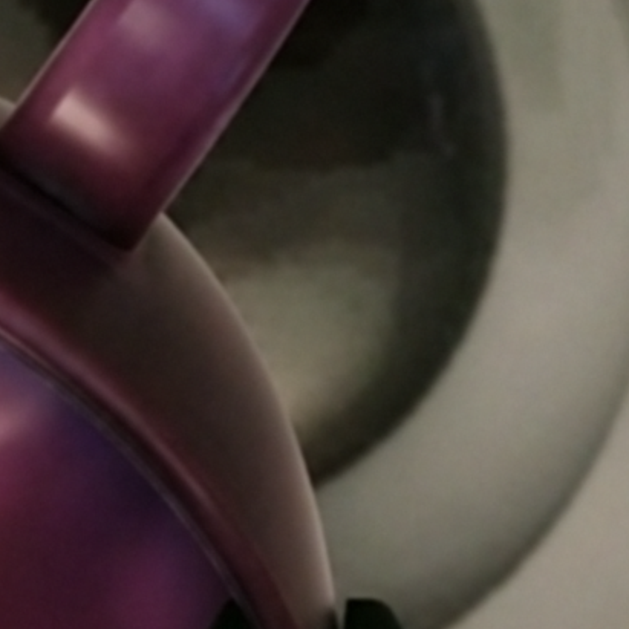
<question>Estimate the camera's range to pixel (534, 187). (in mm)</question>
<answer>168mm</answer>
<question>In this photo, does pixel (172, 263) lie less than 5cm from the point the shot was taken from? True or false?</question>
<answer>false</answer>
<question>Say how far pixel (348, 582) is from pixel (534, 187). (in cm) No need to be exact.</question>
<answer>6cm</answer>
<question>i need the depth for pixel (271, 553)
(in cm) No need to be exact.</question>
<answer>9cm</answer>
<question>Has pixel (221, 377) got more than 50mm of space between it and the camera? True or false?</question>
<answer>true</answer>
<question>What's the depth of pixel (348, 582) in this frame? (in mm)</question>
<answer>191mm</answer>
